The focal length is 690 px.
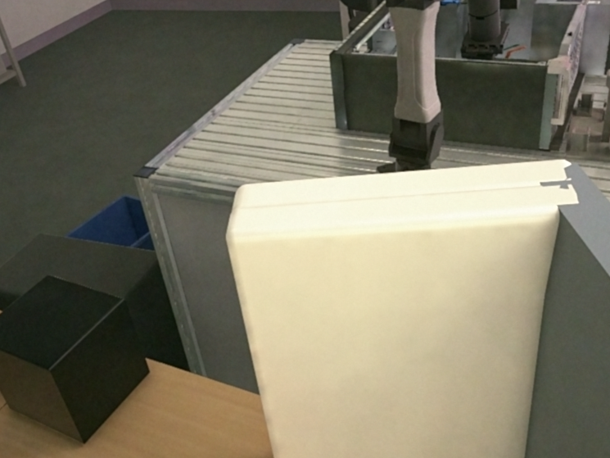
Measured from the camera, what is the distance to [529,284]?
632 mm

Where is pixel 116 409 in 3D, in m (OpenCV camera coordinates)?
(-0.281, 0.268, 1.009)

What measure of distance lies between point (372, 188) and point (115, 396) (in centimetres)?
56.8

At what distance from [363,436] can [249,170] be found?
76.5cm

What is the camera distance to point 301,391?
2.386 feet

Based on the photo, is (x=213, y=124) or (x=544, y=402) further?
(x=213, y=124)

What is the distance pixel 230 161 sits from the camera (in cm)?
146.2

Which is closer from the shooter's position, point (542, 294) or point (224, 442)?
point (542, 294)

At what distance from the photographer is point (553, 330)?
2.058 feet

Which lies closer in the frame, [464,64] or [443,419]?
[443,419]

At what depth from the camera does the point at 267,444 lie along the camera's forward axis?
932 mm

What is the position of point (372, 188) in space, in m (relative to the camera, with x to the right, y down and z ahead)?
(0.064, -0.038, 0.647)

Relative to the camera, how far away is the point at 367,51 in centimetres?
160.5

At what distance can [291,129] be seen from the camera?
1.553 meters

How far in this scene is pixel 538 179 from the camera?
24.74 inches

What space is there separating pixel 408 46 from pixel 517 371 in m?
0.593

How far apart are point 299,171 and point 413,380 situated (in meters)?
0.748
